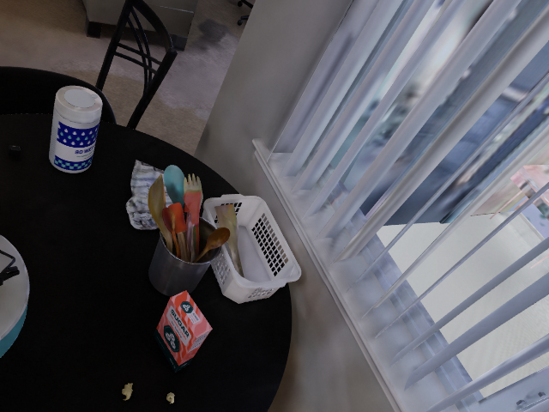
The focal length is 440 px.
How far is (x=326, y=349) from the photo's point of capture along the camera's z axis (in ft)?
3.97

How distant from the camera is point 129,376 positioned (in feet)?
2.97

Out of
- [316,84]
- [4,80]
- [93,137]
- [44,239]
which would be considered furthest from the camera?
[4,80]

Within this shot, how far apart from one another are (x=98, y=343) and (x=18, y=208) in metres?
0.39

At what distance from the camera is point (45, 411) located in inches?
31.66

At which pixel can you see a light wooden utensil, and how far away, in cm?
(154,209), 93.5 cm

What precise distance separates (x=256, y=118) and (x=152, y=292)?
66.8cm

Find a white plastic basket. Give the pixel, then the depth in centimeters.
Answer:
[238,293], 110.1 centimeters

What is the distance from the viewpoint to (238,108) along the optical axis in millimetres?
1534

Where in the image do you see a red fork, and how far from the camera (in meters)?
[190, 198], 1.007 meters

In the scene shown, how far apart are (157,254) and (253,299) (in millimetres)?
286

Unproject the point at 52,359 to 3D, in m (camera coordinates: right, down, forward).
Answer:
(-0.435, 0.300, 0.866)

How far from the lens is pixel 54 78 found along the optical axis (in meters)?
1.83

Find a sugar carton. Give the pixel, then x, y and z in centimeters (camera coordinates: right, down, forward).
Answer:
[188,331], at (-16.7, 24.4, 85.7)

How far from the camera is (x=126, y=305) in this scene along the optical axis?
3.291 ft

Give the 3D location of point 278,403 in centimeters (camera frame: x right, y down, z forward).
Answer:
(1.2, 63.5, 141.9)

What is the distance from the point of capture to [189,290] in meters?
1.07

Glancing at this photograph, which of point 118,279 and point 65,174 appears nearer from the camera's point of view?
point 118,279

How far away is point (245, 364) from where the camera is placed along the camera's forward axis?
1.03 m

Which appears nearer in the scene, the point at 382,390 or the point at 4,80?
the point at 382,390

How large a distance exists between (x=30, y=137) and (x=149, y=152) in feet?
1.06
